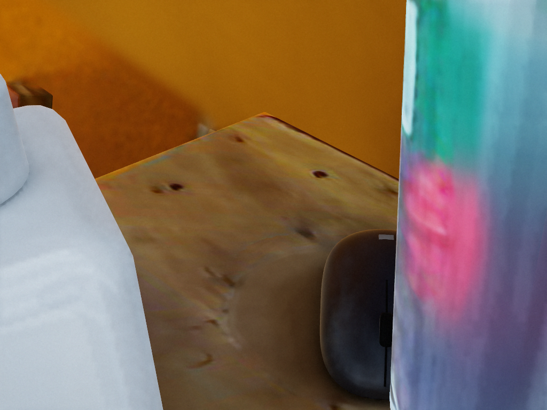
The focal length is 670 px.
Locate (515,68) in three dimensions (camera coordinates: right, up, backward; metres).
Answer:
(0.043, 0.024, -0.118)

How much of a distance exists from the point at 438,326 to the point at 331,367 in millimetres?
133

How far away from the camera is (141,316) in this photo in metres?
0.136

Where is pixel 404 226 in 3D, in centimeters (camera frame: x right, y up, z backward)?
(3.1, -0.5, -15.7)

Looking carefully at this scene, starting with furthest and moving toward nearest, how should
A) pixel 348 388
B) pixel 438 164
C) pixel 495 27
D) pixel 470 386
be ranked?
pixel 348 388
pixel 470 386
pixel 438 164
pixel 495 27

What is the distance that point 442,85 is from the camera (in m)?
0.128

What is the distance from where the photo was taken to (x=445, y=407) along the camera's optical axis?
0.167m

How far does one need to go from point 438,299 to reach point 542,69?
0.059 m

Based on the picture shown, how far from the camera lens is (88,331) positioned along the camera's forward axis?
126mm

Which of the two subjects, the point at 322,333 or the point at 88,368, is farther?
the point at 322,333

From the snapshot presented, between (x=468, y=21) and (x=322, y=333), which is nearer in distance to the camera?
(x=468, y=21)

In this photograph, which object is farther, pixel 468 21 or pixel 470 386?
pixel 470 386

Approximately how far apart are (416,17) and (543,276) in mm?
60

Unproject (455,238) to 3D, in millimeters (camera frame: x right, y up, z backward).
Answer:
(39, -7, -142)

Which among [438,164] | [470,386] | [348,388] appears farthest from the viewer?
[348,388]

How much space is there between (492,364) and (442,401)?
0.064 feet

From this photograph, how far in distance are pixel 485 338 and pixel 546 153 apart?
1.88 inches

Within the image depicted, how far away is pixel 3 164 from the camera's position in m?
0.132

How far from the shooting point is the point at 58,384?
12.9 centimetres

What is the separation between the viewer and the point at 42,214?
0.429 feet

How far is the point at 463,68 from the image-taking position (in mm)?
123

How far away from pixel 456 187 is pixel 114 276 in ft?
0.229

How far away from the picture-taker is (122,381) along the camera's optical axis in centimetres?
13.6
